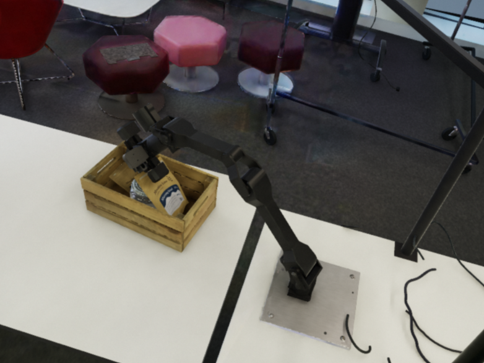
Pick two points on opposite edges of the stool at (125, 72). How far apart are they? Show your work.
True size ≈ 56.7 cm
Edge pixels: (125, 35), (125, 119)
Size in the image = 119 - 35 = 84 px
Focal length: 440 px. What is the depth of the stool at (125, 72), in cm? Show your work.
Depth = focal length × true size / size in the image = 440 × 56.7 / 84 = 297.0 cm
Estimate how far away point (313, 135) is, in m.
3.06
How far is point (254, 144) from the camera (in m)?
2.92
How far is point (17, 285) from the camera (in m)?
1.21
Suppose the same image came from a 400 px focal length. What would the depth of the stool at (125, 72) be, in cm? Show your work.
Depth = focal length × true size / size in the image = 400 × 56.7 / 84 = 270.0 cm
